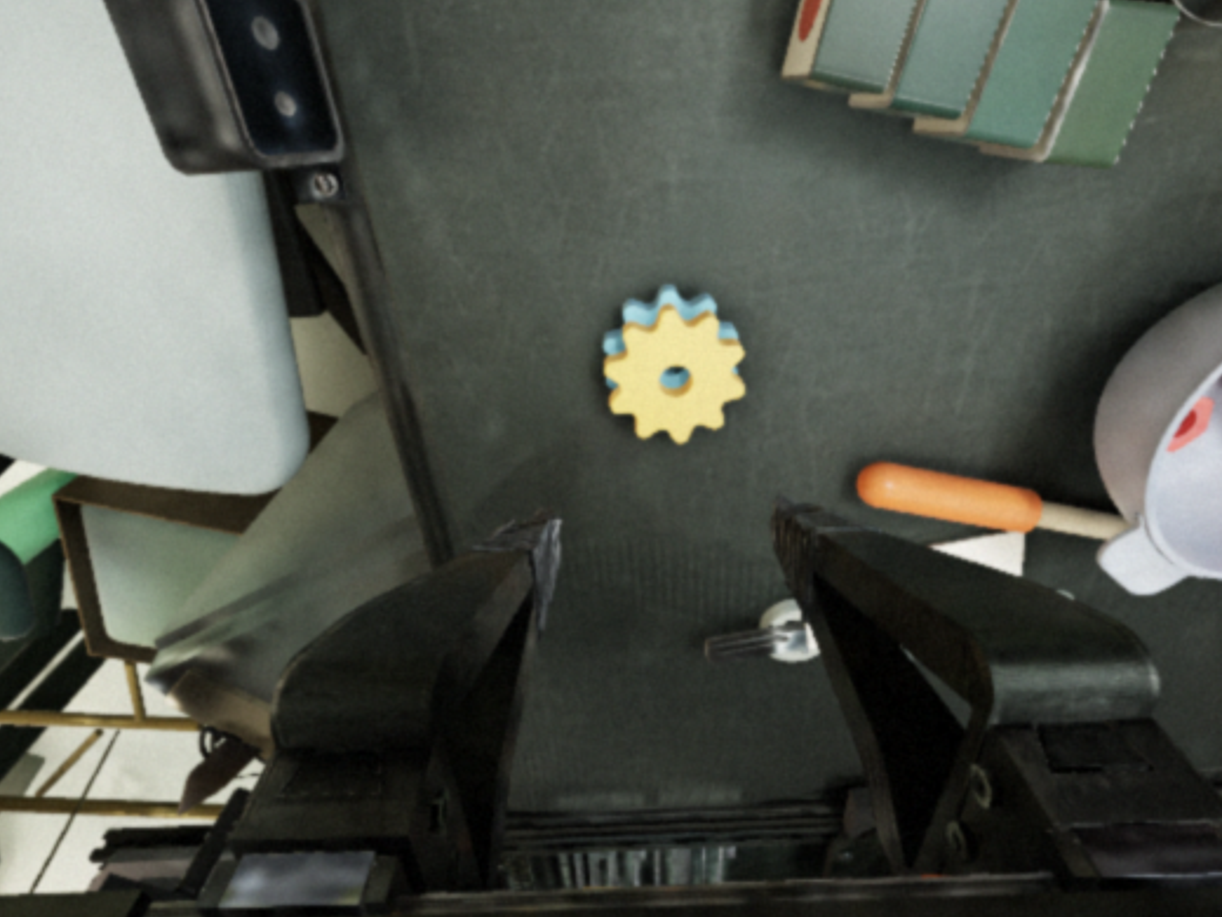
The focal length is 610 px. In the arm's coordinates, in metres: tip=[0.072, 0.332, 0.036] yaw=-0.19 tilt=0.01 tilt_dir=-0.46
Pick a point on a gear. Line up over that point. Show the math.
Gear: pixel (633, 311)
Going straight down, the gripper lands at: (646, 371)
Offset right in the image ~ -0.004 m
Offset up in the image ~ 0.020 m
Image right, in the arm's axes = (cos(yaw), sin(yaw)) = (cos(-0.19), sin(-0.19)) = (0.982, -0.189)
Image up, in the arm's axes = (-sin(yaw), cos(yaw)) = (0.189, 0.982)
Move = offset right * image right + offset up * image up = -0.004 * (0.982, -0.189) + 0.020 * (0.189, 0.982) = (0.000, 0.020) m
Goal = tip + move = (0.072, 0.332) + (0.000, 0.020) = (0.072, 0.352) m
Distance to move = sqrt(0.000**2 + 0.020**2) = 0.02000 m
Lined up before moving (within 0.02 m)? 0.02000 >= 0.02, so no
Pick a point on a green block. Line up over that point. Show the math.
Green block: pixel (964, 1)
Going straight down, the gripper lands at: (646, 371)
Offset right in the image ~ 0.081 m
Offset up in the image ~ 0.105 m
Image right, in the arm's axes = (cos(yaw), sin(yaw)) = (cos(-0.19), sin(-0.19)) = (0.982, -0.189)
Image up, in the arm's axes = (-sin(yaw), cos(yaw)) = (0.189, 0.982)
Move = offset right * image right + offset up * image up = 0.081 * (0.982, -0.189) + 0.105 * (0.189, 0.982) = (0.099, 0.088) m
Goal = tip + move = (0.072, 0.332) + (0.099, 0.088) = (0.171, 0.420) m
Distance to move = sqrt(0.099**2 + 0.088**2) = 0.132 m
Lined up before moving (within 0.02 m)? 0.132 >= 0.02, so no
